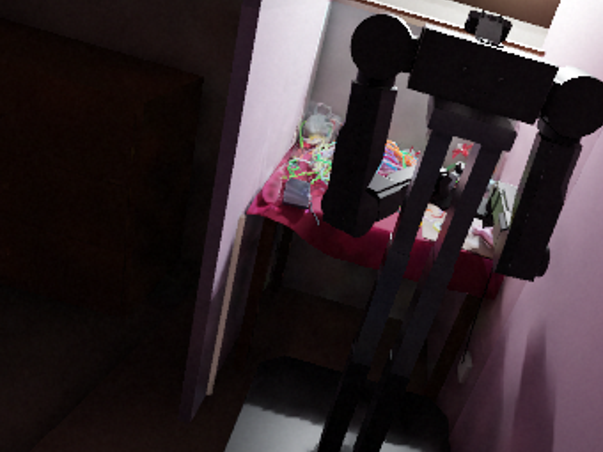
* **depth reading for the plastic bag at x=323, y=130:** 1.9 metres.
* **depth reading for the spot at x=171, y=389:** 1.8 metres.
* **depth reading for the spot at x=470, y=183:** 0.9 metres.
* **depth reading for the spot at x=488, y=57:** 0.9 metres.
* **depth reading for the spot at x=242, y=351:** 1.8 metres.
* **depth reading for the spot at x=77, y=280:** 1.9 metres.
